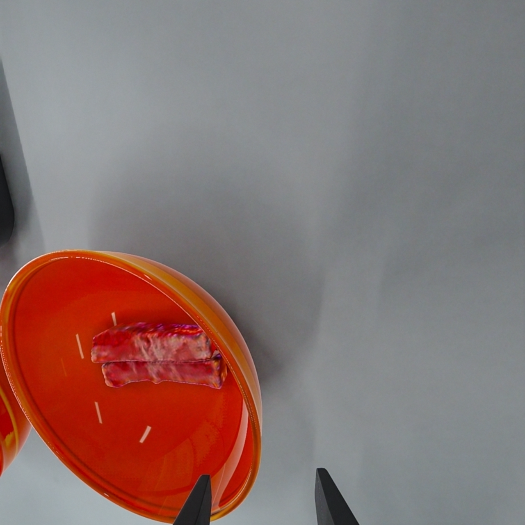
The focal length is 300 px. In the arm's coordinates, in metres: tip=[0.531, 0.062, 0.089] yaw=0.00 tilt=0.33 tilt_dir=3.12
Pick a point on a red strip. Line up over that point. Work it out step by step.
Red strip: pixel (186, 340)
Where the gripper would land: (303, 362)
Gap right in the picture ≈ -0.060 m
Gap up in the picture ≈ 0.017 m
Picture right, in the arm's axes = (cos(yaw), sin(yaw)) = (cos(0.00), sin(0.00)) = (1.000, 0.000)
Picture up, in the arm's axes = (-sin(yaw), cos(yaw)) = (0.000, 1.000)
Move = gap right × picture right + gap up × picture up = -0.060 × (1.000, 0.000) + 0.017 × (0.000, 1.000) = (-0.060, 0.017) m
Target = tip + move = (0.531, 0.062) + (-0.060, 0.017) = (0.471, 0.079) m
Distance to move = √((-0.060)² + 0.017²) = 0.062 m
Lined up already (within 0.02 m)? 0.062 ≥ 0.02, so no
